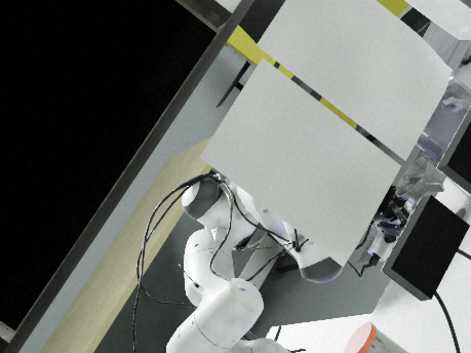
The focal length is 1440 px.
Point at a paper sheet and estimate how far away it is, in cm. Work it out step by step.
Pixel: (324, 158)
Edge pixels: (231, 107), (373, 216)
Size in pixels = sqrt((373 - 231)**2 + (216 - 107)**2) = 179 px
Physical size ~ 29.1 cm
Depth = focal length * physical size / size in pixels = 1440 * 29.1 / 179 = 234.1 cm
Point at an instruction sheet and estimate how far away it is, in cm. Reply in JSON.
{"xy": [373, 71], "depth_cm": 236.3}
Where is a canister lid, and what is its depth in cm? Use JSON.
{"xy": [355, 347], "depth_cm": 247.8}
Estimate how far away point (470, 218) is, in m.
2.80
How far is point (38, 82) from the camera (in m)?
2.12
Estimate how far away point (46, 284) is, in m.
2.05
